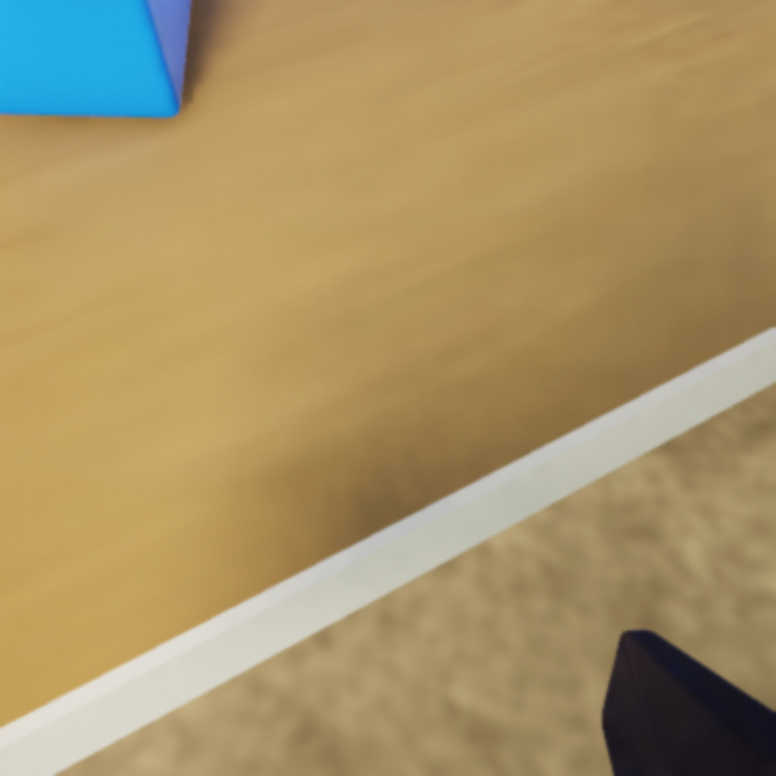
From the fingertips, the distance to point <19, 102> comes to 24cm.
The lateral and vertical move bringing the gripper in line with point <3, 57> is 6cm left and 2cm up.
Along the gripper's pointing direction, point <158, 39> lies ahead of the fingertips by 23cm.
